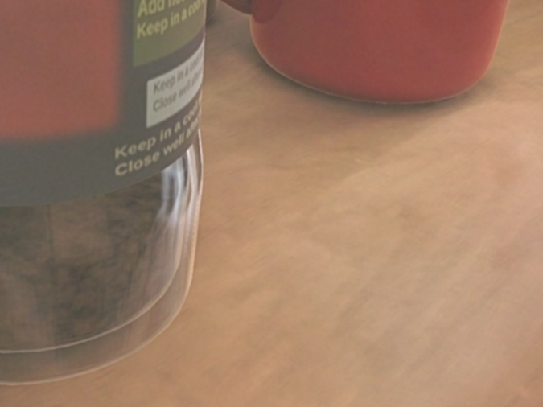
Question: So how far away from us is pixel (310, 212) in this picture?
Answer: approx. 22.2 cm

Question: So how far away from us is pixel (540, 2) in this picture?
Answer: approx. 37.2 cm

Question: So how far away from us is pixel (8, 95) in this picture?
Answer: approx. 13.3 cm

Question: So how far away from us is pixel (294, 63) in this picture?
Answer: approx. 27.4 cm

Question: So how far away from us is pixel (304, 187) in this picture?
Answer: approx. 23.1 cm

